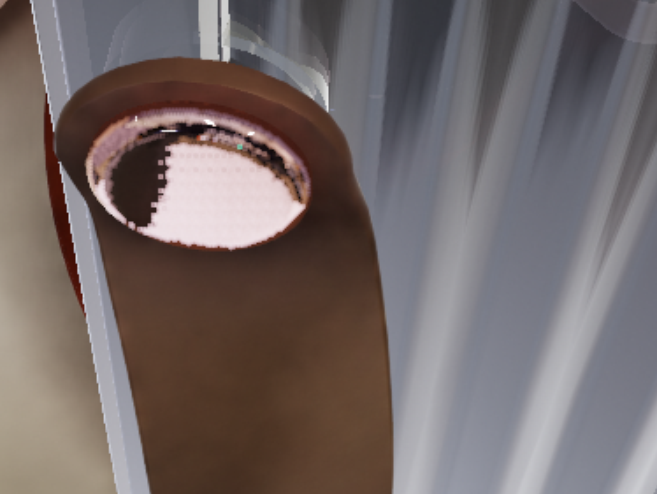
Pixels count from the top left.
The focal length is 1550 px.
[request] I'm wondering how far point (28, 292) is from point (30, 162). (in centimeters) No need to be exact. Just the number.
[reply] 3
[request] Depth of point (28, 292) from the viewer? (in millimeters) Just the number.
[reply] 310
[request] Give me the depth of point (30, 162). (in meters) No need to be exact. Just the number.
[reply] 0.33
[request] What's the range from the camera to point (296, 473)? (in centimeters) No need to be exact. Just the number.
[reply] 12
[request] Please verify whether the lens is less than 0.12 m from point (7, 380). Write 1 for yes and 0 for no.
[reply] 0
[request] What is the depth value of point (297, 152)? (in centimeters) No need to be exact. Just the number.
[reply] 10
